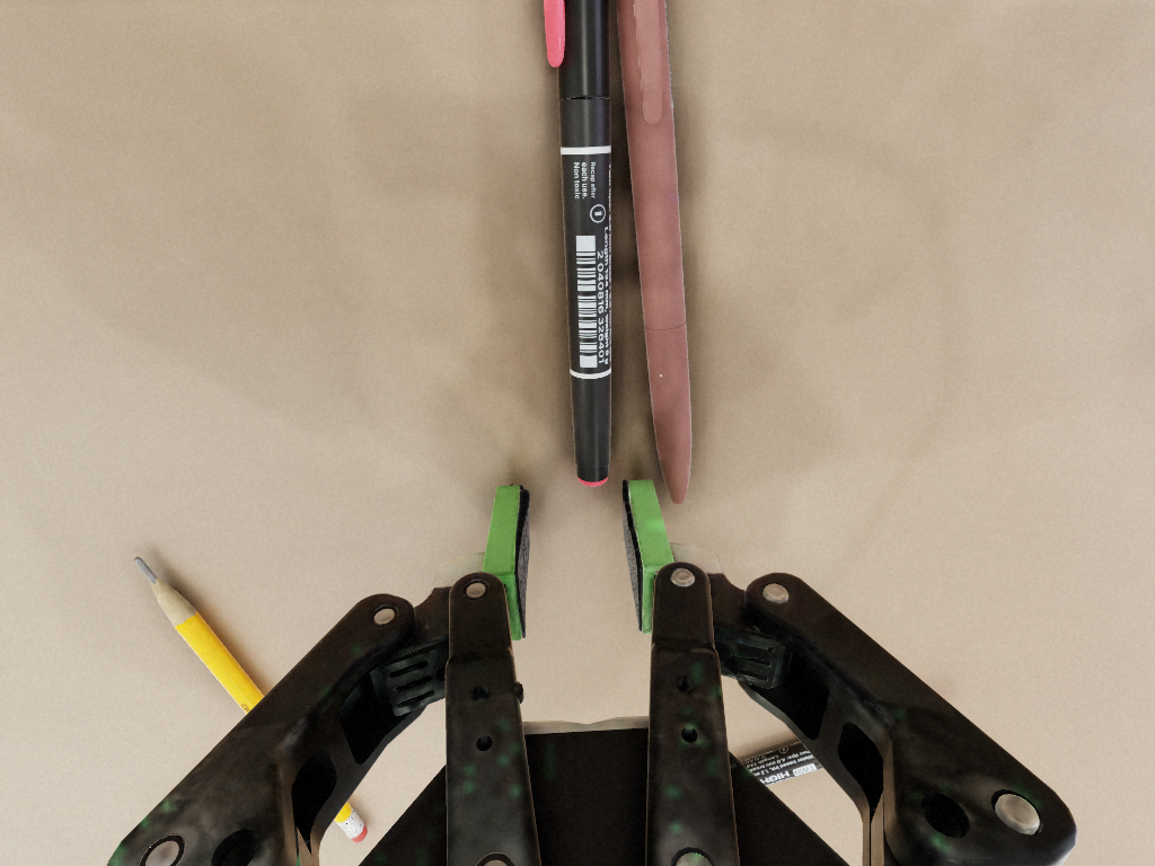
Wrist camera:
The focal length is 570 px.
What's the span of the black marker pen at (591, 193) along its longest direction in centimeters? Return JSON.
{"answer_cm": 9.2}
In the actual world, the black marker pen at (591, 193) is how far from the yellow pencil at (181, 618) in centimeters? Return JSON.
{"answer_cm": 18.1}
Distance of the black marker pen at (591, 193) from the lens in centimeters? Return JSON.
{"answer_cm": 12.1}
